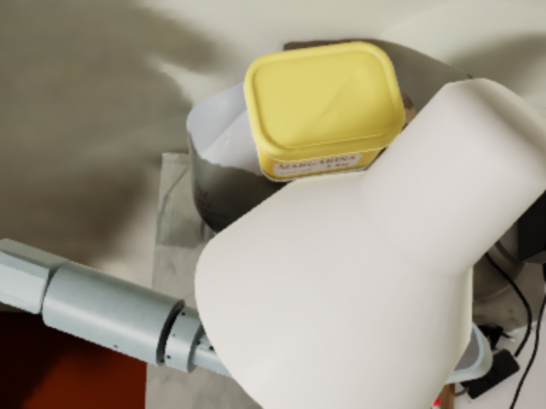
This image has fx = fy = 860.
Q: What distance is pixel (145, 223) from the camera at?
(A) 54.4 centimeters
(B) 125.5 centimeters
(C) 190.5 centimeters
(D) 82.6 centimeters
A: B
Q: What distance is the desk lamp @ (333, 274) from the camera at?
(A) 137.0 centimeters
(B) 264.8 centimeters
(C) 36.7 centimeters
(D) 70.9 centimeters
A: C
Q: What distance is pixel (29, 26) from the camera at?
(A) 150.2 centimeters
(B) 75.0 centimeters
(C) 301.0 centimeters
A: B
